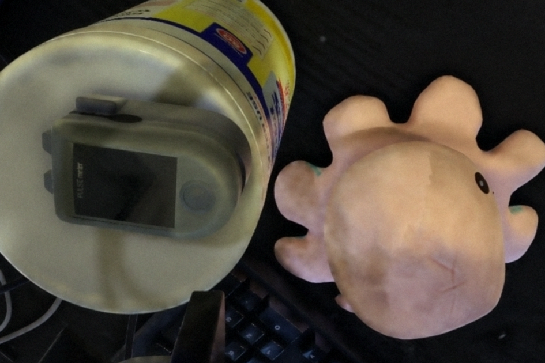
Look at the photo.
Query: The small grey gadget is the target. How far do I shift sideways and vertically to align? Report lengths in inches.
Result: 2.8 inches left and 1.2 inches up, then it's aligned.
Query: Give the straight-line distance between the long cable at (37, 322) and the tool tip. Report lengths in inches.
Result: The long cable at (37, 322) is 16.7 inches away.
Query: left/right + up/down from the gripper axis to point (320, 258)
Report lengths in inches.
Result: The alignment correction needed for point (320, 258) in the gripper's own frame is 0.2 inches left and 3.5 inches down.
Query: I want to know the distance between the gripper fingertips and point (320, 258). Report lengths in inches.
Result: approx 10.9 inches
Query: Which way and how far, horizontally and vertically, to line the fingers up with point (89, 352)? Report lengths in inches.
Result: About 6.0 inches left and 5.4 inches down.
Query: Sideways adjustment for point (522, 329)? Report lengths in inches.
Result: Approximately 5.7 inches right.
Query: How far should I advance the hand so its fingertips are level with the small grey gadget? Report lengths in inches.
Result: 1.7 inches or so.
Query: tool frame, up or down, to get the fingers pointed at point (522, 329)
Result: In the gripper frame, the vertical direction toward point (522, 329) is down.
